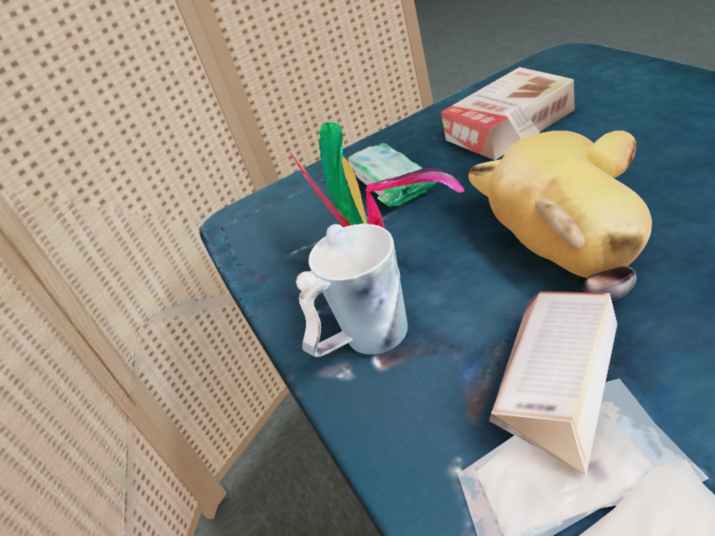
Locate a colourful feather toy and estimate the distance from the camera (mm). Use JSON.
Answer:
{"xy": [355, 214], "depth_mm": 652}

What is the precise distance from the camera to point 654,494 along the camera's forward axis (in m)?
0.40

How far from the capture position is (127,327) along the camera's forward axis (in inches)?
43.33

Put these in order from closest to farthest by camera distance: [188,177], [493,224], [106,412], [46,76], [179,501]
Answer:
[493,224], [46,76], [106,412], [188,177], [179,501]

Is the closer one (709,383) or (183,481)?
(709,383)

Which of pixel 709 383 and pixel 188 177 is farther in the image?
pixel 188 177

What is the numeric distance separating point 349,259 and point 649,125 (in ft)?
1.49

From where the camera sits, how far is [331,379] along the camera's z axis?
1.890 feet

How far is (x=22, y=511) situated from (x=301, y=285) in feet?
2.19

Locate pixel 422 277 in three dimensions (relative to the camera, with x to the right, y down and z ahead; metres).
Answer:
(0.071, 0.010, 0.657)

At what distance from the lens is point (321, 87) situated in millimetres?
1330

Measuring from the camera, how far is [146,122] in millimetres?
1063

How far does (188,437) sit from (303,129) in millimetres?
715

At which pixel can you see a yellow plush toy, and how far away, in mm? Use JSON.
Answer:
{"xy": [582, 219], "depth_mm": 538}

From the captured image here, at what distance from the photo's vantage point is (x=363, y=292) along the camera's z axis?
20.72 inches

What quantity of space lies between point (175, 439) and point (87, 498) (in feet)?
0.83

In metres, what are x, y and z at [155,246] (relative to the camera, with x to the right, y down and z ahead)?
(-0.379, -0.040, 1.124)

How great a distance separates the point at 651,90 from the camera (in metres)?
0.84

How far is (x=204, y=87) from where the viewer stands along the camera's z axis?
115.7 cm

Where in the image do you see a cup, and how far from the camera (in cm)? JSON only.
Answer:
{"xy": [359, 279], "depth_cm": 51.5}
